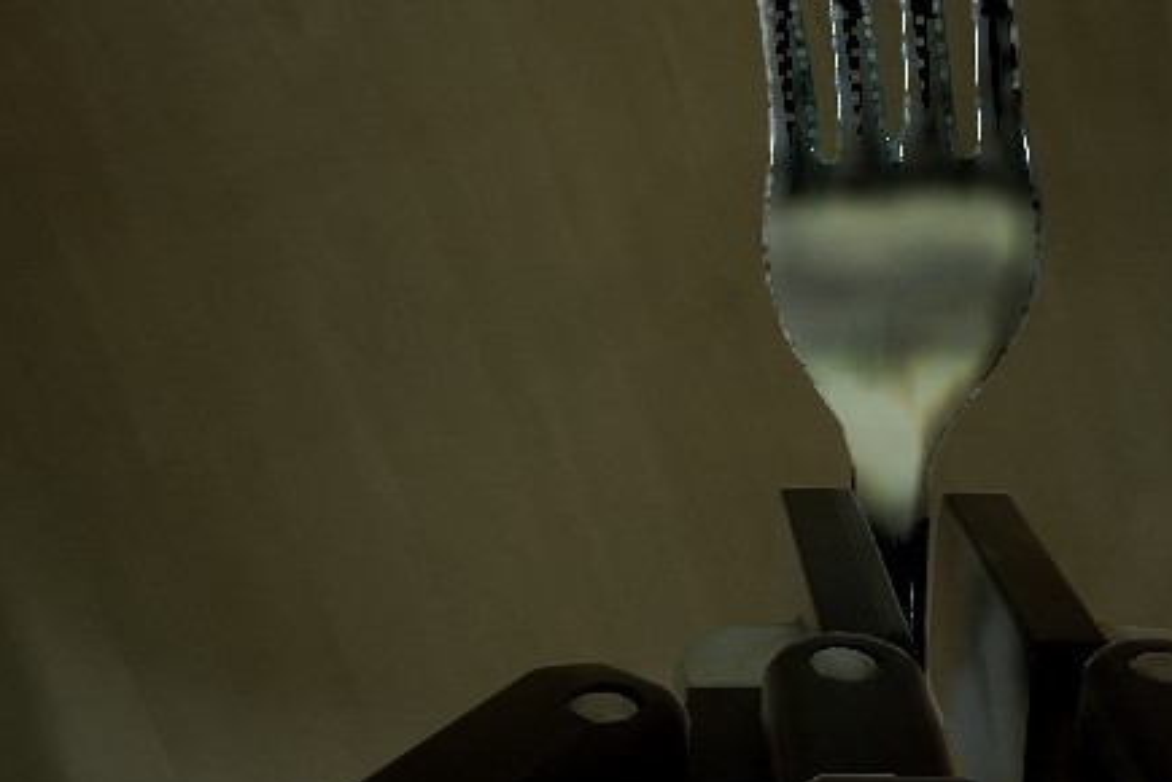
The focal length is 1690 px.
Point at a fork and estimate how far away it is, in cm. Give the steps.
Location: (928, 265)
Edge pixels: (786, 339), (1017, 334)
Apparent span = sqrt((1017 - 786)^2 + (339 - 334)^2) = 231 px
Physical span ≈ 2.3 cm
Distance = focal length * physical span / apparent span = 1690 * 2.3 / 231 = 16.8 cm
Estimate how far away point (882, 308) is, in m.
0.168
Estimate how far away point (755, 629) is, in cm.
14.3
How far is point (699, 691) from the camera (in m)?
0.132
